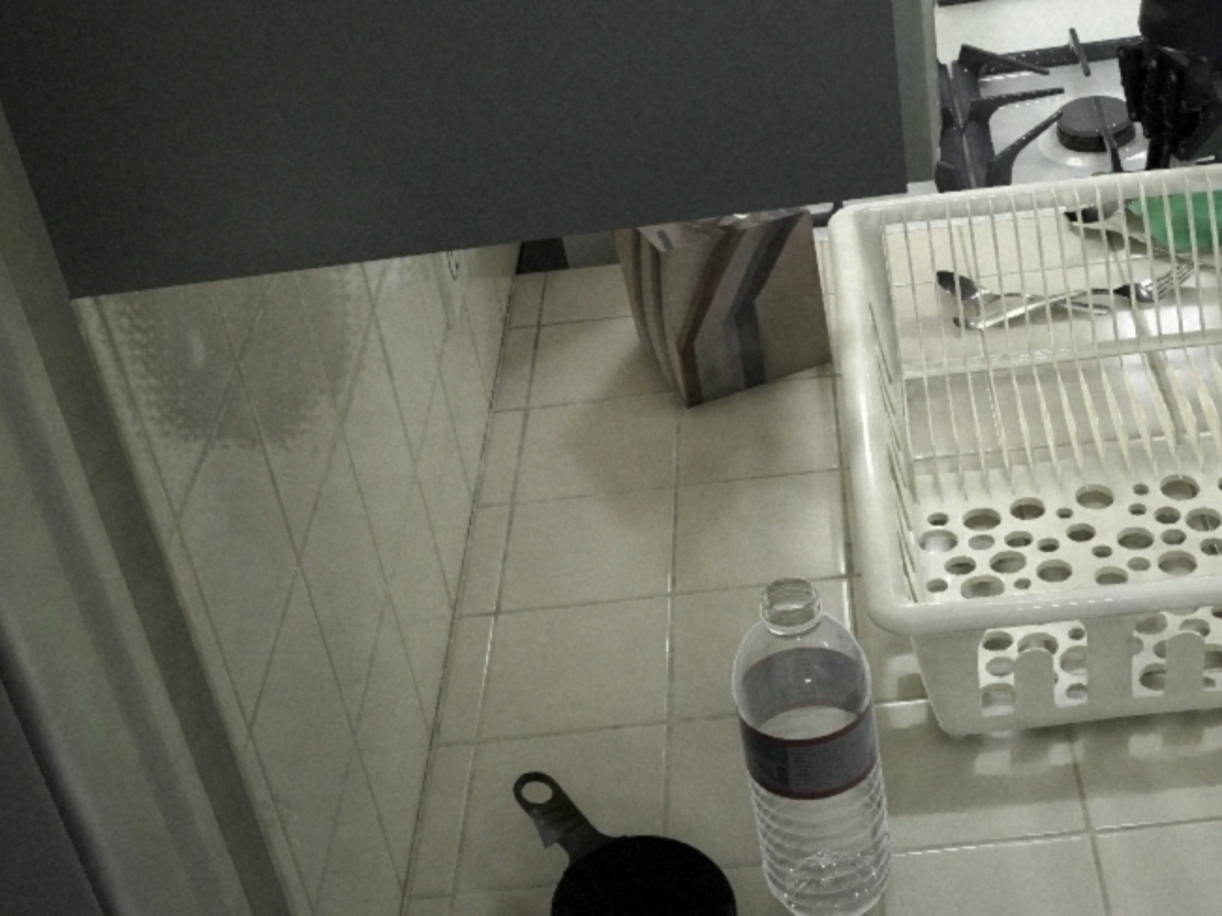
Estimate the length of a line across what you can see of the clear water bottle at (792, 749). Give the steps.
Physical size ≈ 6.3 cm
Edges: (745, 755), (878, 739)
Size in the image = √((878 − 745)² + (755 − 739)²) = 134 px
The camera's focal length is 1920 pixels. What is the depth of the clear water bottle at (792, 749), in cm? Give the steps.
Distance from the camera = focal length × physical size ÷ size in the image = 1920 × 6.3 ÷ 134 = 90.3 cm
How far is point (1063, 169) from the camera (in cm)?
164.7
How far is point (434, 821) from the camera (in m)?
1.04
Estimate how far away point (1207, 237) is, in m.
1.44
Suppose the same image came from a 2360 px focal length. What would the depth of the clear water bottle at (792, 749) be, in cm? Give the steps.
Distance from the camera = focal length × physical size ÷ size in the image = 2360 × 6.3 ÷ 134 = 111.0 cm
